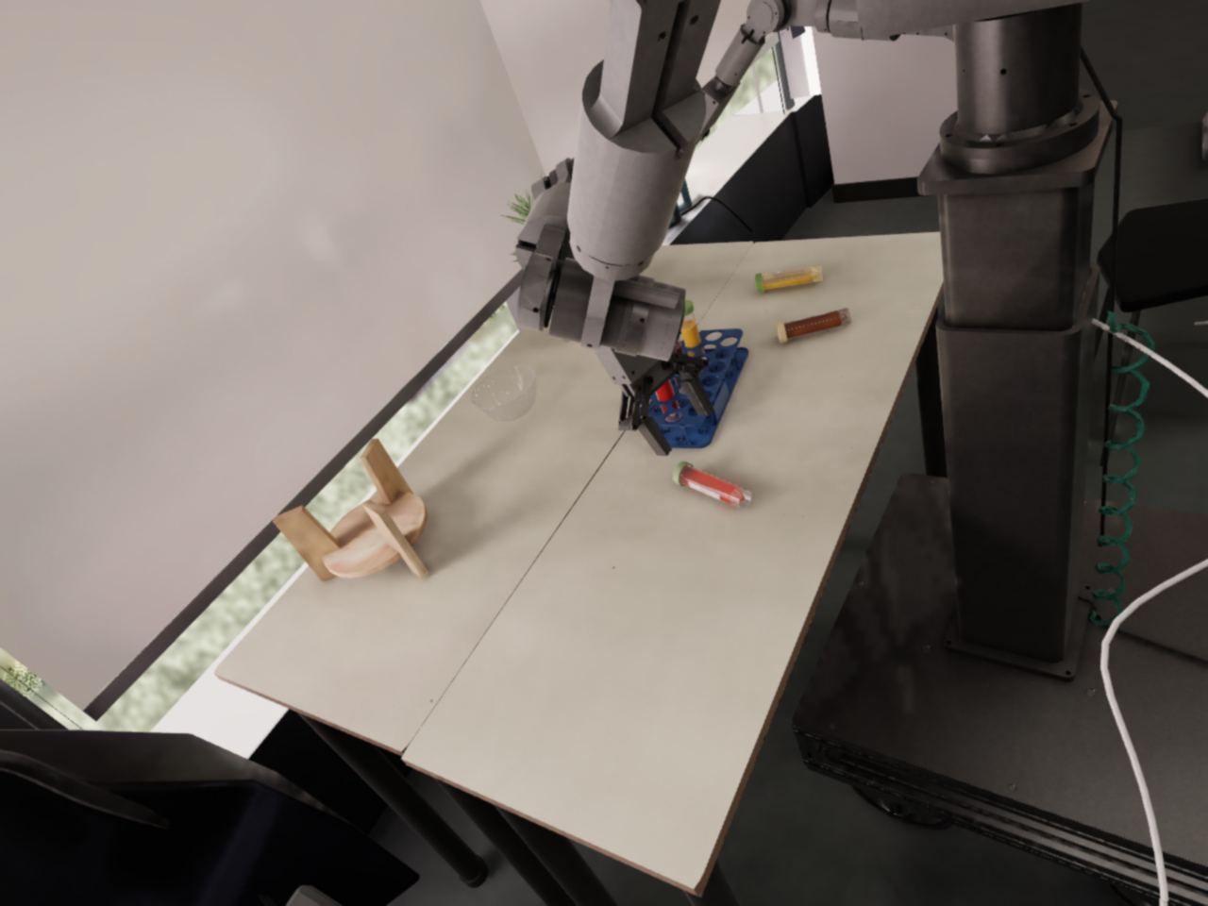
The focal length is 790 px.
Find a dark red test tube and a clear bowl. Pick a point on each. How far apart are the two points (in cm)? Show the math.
Dark red test tube: pixel (802, 324), depth: about 130.5 cm
Clear bowl: pixel (496, 391), depth: about 146.3 cm
Offset across the image: about 53.3 cm
Depth offset = 146.3 - 130.5 = 15.8 cm
Distance = sqrt(offset across the image^2 + depth offset^2) = sqrt(53.3^2 + 15.8^2) = 55.6 cm
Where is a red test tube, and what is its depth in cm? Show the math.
Pixel: (707, 486)
Edges: (681, 472), (750, 502)
Apparent span = sqrt((750 - 681)^2 + (502 - 472)^2) = 75 px
True span: about 10.7 cm
Distance from the camera = focal length * true span / apparent span = 790 * 10.7 / 75 = 112.7 cm
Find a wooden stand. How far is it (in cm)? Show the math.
Pixel: (385, 525)
Edges: (315, 573), (415, 494)
Apparent span = sqrt((415 - 315)^2 + (573 - 494)^2) = 127 px
True span: about 19.1 cm
Distance from the camera = focal length * true span / apparent span = 790 * 19.1 / 127 = 118.8 cm
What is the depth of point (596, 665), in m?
0.95
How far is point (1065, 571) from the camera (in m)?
1.02
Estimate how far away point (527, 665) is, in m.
0.98
